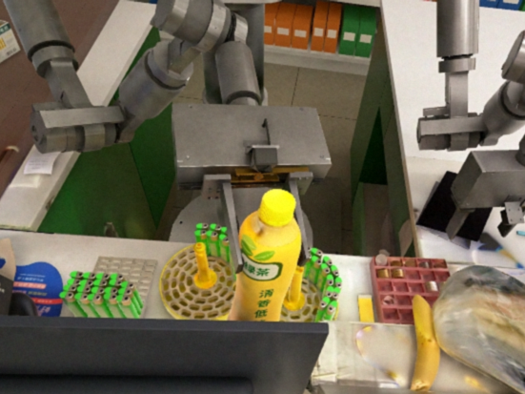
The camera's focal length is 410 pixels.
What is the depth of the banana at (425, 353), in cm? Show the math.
True size ≈ 13.7 cm
Endpoints: (424, 390), (427, 302)
Size in pixels = √((427 - 424)² + (390 - 302)²) = 88 px
Depth = focal length × true size / size in pixels = 410 × 13.7 / 88 = 63.8 cm
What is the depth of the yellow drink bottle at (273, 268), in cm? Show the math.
True size ≈ 5.1 cm
Endpoints: (243, 264), (294, 271)
Size in pixels = √((294 - 243)² + (271 - 264)²) = 51 px
Depth = focal length × true size / size in pixels = 410 × 5.1 / 51 = 41.0 cm
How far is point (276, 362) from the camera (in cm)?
35.4
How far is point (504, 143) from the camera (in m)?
1.077
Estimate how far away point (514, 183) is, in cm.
61.2
